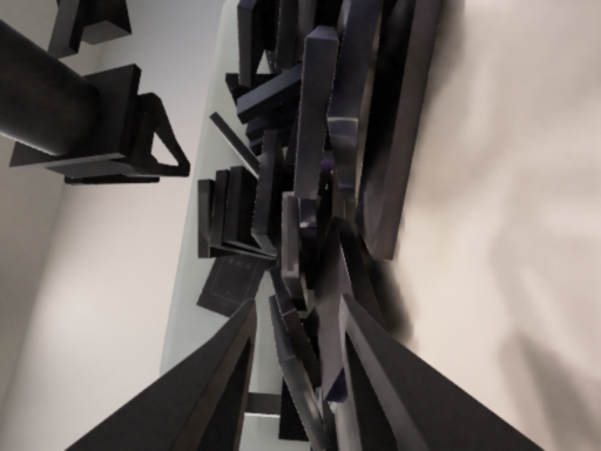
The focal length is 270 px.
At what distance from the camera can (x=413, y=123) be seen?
17.8 cm

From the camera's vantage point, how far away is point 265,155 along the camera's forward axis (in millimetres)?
331

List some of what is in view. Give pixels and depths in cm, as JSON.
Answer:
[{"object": "flat black box", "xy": [313, 141], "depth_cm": 16.3}]

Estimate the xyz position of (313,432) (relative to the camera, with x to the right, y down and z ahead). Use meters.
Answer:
(0.012, 0.187, 0.240)

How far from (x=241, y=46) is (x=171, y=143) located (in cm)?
16.2

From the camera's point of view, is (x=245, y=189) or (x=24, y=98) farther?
(x=245, y=189)

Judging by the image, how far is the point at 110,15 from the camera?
195 millimetres

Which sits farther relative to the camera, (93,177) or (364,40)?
(93,177)

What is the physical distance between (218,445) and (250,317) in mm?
38

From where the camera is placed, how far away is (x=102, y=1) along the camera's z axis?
18.9 centimetres

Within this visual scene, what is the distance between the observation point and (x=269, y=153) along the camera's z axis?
332 millimetres

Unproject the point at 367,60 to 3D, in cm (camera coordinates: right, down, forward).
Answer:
(3.7, -9.0, 14.4)

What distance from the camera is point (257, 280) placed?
19.02 inches

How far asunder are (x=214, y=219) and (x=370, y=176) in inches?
7.31

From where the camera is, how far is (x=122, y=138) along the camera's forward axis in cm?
16.7

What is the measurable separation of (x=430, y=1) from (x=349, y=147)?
9.3 cm

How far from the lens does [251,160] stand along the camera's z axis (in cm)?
44.2

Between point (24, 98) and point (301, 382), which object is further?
point (301, 382)
